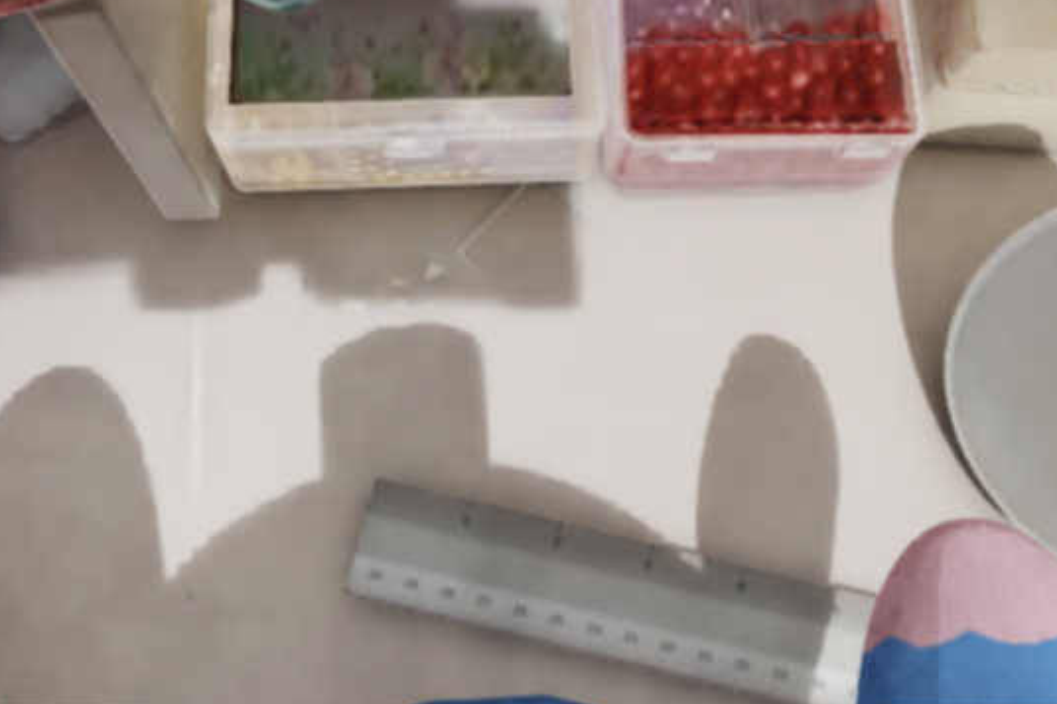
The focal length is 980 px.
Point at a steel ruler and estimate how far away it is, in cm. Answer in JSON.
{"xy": [793, 622], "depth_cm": 26.1}
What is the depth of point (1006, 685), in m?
0.162
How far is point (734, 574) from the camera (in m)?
0.264
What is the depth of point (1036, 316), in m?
0.240
